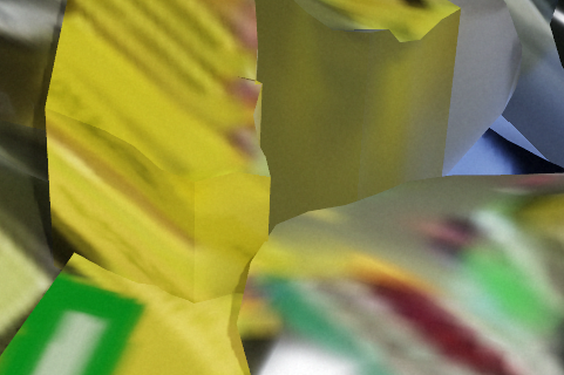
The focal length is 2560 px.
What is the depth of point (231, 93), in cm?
61.3
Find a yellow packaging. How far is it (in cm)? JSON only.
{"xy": [184, 144], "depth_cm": 61.0}
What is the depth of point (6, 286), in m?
0.67
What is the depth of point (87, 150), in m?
0.63
